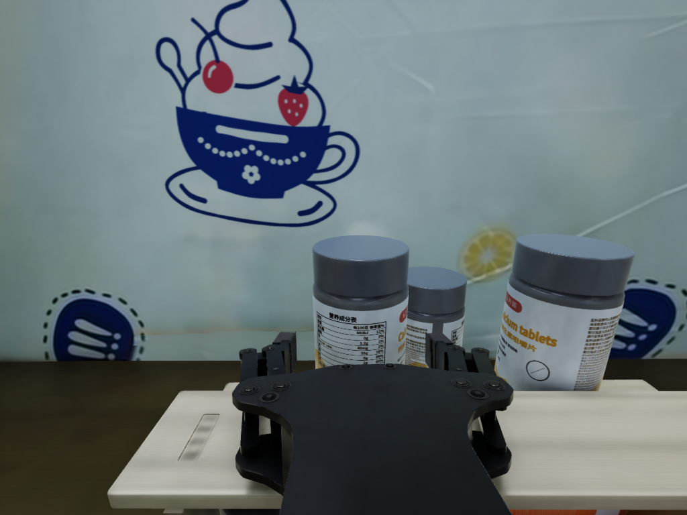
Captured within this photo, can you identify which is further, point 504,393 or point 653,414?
point 653,414

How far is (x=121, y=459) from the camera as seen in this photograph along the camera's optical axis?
0.852 feet

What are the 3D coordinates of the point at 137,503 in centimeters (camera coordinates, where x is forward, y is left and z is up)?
(11.3, 7.3, -8.8)

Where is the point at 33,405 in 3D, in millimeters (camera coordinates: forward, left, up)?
(318, 312, -149)

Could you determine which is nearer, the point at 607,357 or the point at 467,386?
the point at 467,386

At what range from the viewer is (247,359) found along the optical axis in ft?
0.438

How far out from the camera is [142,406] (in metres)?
0.316

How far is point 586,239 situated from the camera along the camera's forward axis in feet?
0.585

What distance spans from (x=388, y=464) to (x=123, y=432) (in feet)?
1.054

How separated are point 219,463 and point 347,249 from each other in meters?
0.106

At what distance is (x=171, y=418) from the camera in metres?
0.145

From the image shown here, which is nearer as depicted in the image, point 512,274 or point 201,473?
point 201,473

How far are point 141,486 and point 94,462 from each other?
210mm

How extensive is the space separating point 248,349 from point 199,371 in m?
0.273

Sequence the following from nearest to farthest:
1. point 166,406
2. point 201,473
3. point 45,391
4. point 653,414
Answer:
point 201,473, point 653,414, point 166,406, point 45,391

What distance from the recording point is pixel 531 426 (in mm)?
140

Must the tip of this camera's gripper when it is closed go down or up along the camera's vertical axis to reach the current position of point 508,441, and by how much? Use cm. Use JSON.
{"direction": "down", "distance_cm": 2.9}

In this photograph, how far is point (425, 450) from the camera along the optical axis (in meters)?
0.073

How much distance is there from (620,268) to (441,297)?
0.094m

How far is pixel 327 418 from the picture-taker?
0.086 m

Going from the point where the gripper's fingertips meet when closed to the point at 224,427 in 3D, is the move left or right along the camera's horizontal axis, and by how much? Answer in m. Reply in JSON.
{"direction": "left", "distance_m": 0.062}

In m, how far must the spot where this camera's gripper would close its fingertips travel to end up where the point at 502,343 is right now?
0.087

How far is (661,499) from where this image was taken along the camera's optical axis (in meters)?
0.111

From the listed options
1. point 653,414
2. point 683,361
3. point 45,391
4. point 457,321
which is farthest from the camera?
point 683,361

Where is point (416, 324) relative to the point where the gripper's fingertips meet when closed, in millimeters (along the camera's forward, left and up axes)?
(47, -42, 1)

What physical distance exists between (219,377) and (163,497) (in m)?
0.262

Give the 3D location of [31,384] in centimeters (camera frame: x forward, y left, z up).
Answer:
(34.8, 34.3, -14.0)
